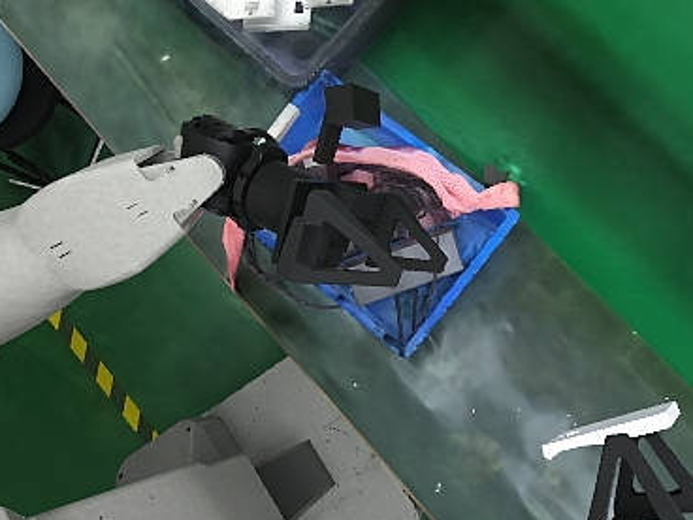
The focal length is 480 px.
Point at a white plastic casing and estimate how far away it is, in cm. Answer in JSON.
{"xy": [601, 430], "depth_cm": 32.9}
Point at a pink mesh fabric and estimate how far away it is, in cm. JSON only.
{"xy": [437, 176], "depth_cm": 52.8}
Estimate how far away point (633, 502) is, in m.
0.381
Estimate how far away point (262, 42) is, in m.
0.667
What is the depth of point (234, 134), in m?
0.407
